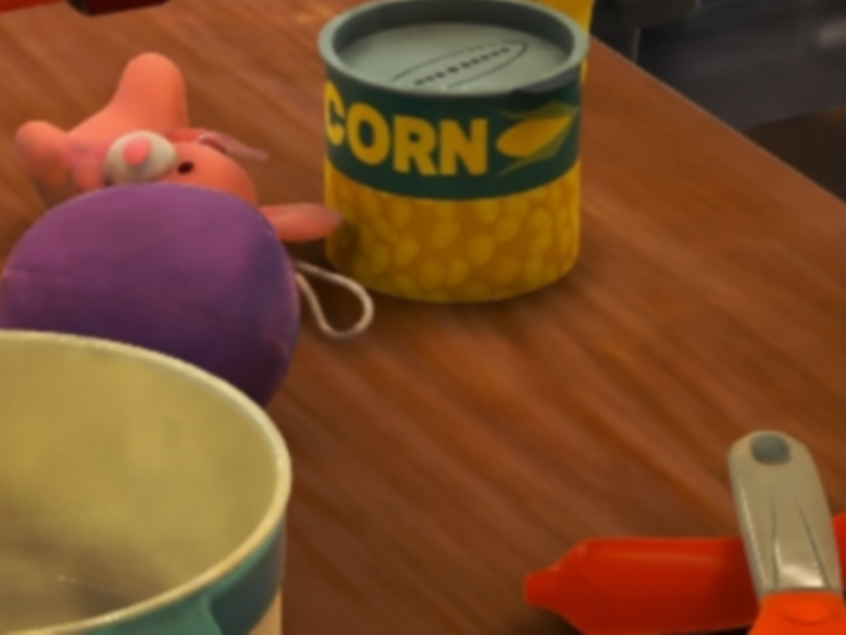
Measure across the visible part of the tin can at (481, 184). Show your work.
Actual span ≈ 6.2 cm
Endpoints: (324, 183), (578, 186)
Span in the image = √((578 − 324)² + (186 − 183)²) = 254 px
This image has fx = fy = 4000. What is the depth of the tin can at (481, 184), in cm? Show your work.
Distance from the camera = focal length × actual span ÷ span in the image = 4000 × 6.2 ÷ 254 = 97.6 cm
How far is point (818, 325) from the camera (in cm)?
95.6
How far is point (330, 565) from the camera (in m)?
0.854
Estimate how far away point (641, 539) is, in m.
0.822
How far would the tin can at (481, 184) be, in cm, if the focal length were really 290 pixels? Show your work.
Distance from the camera = focal length × actual span ÷ span in the image = 290 × 6.2 ÷ 254 = 7.1 cm
